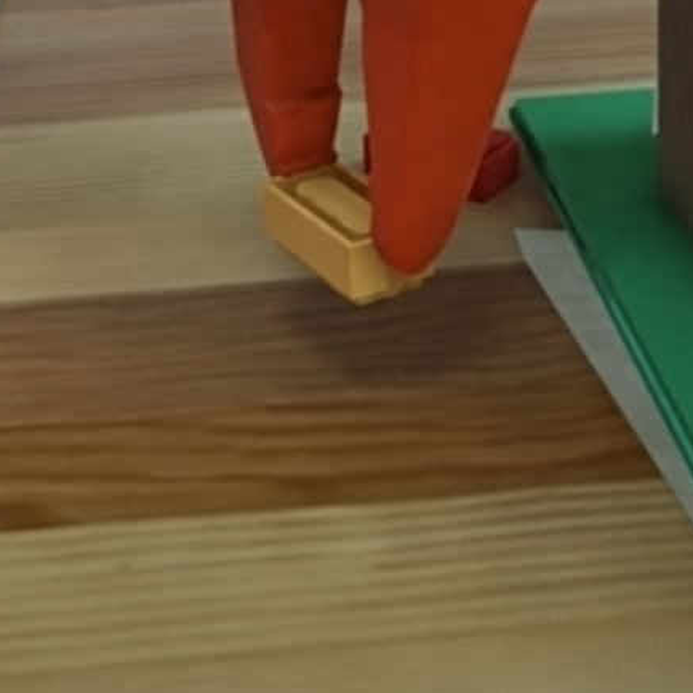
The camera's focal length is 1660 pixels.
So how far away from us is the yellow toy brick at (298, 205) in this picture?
27.4 centimetres.
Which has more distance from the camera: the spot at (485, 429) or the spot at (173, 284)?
The spot at (173, 284) is the farther one.
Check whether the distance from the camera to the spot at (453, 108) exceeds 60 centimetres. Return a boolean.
false
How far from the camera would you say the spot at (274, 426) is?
About 28.3 centimetres from the camera.
